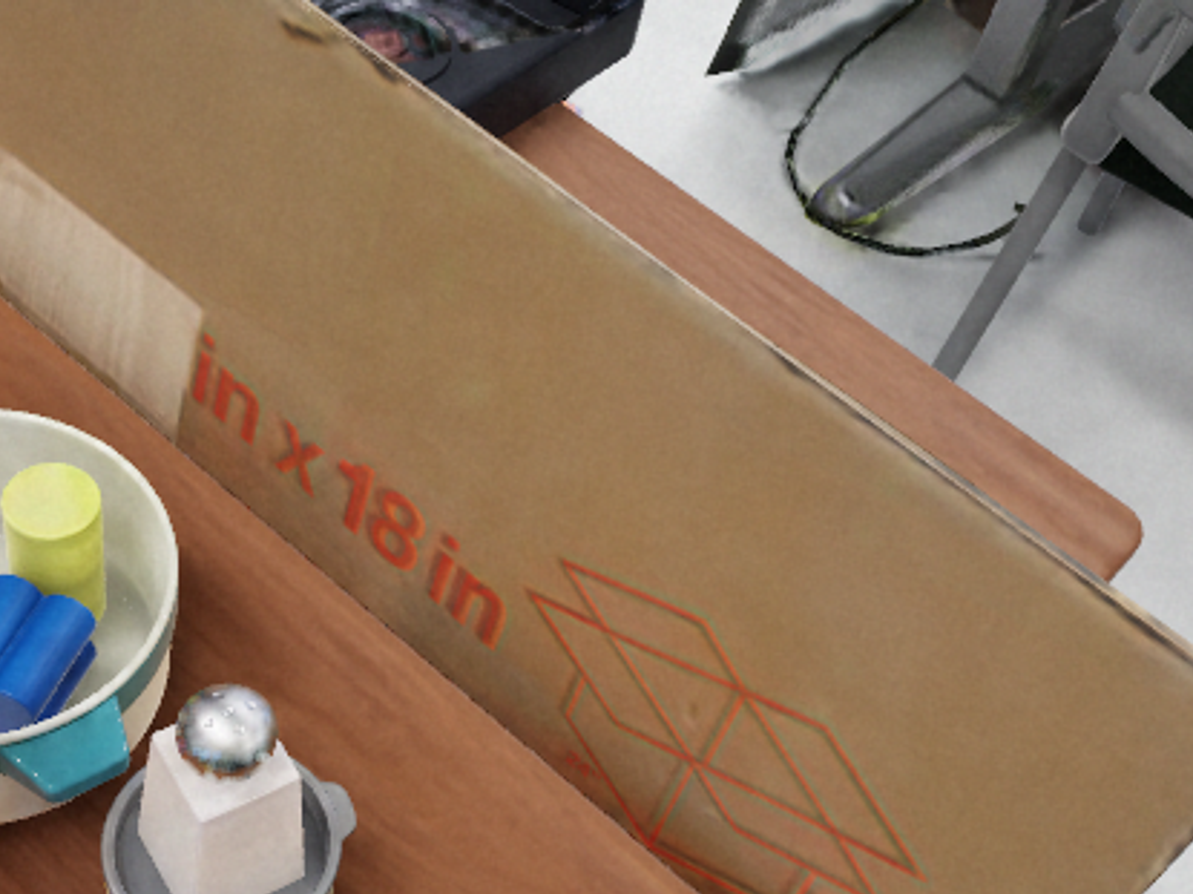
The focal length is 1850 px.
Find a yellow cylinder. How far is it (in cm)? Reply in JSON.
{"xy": [70, 510], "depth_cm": 57.1}
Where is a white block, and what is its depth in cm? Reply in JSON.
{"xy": [196, 835], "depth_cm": 47.1}
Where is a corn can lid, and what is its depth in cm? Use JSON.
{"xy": [122, 843], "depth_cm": 51.9}
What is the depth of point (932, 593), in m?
0.53
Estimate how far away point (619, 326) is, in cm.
55.6
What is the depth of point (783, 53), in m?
2.11
